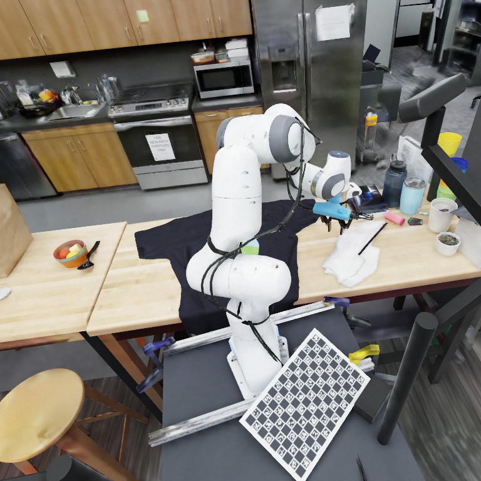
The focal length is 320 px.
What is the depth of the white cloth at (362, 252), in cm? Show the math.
Real span ≈ 20.1 cm
Opposite edges: (337, 238), (378, 261)
Apparent span = sqrt((378 - 337)^2 + (261 - 238)^2) = 47 px
Distance = focal length * real span / apparent span = 320 * 20.1 / 47 = 136.9 cm
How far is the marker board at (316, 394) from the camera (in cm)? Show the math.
Real span ≈ 29.9 cm
Opposite edges: (269, 453), (347, 357)
Apparent span = sqrt((347 - 269)^2 + (453 - 357)^2) = 124 px
Distance = focal length * real span / apparent span = 320 * 29.9 / 124 = 77.2 cm
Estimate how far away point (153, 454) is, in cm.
170.4
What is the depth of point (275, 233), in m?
1.423
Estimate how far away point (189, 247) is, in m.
1.398
